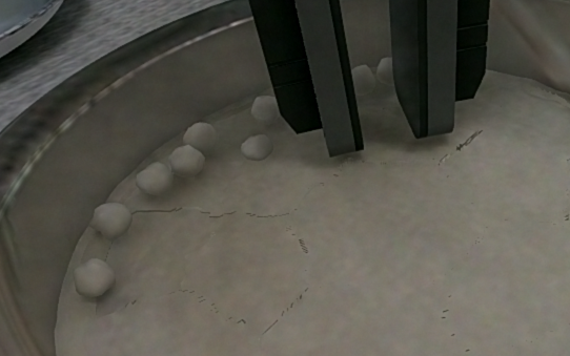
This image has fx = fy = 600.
(1) Q: distance between pixel <284, 74> and the whitish food at <351, 210>?
[A] 2.6 centimeters
[B] 1.3 centimeters
Solution: A
(2) At what distance from the camera does pixel <299, 121> appear?
[A] 24.9 centimeters
[B] 7.3 centimeters
[C] 16.6 centimeters
[D] 11.0 centimeters
Solution: D
(3) What depth would a depth sensor at the camera report for pixel <348, 132>?
[A] 5.2 centimeters
[B] 10.8 centimeters
Solution: B
(4) What distance is the whitish food at <351, 210> from the camera at?
[A] 10.3 centimeters
[B] 2.6 centimeters
[C] 4.1 centimeters
[D] 6.5 centimeters
Solution: A
(5) In this picture, how far from the camera is pixel <67, 153>?
[A] 11.4 centimeters
[B] 22.2 centimeters
Solution: A
